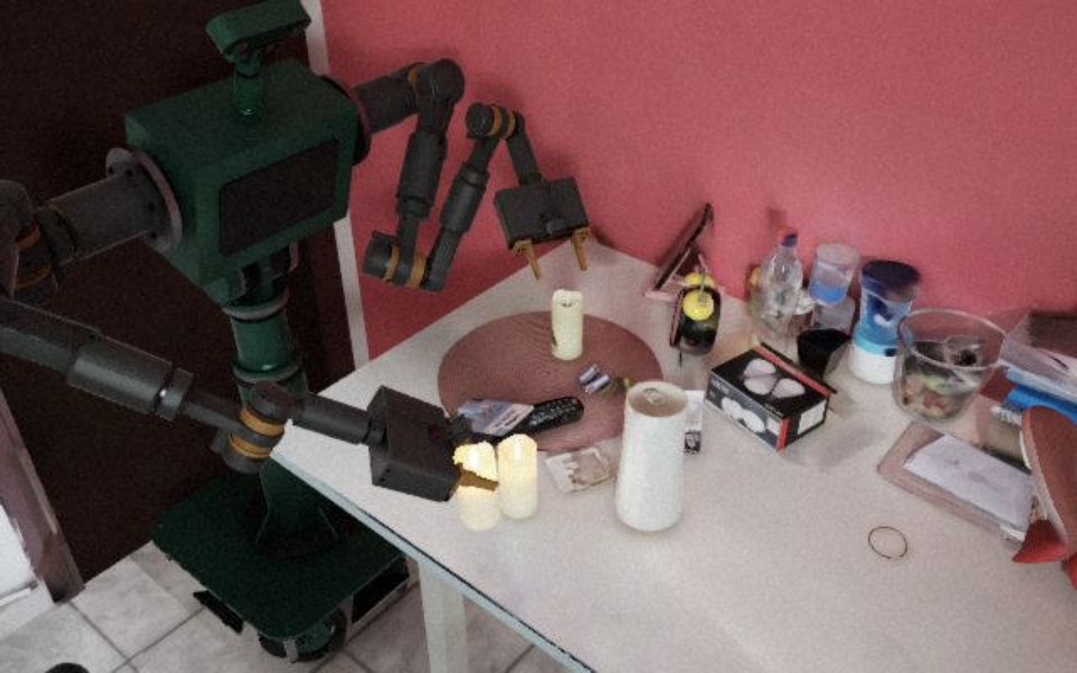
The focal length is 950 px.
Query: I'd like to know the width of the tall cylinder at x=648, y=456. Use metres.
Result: Approx. 0.08 m
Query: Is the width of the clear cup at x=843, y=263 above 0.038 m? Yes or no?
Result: Yes
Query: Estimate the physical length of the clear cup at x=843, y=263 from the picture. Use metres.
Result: Approx. 0.11 m
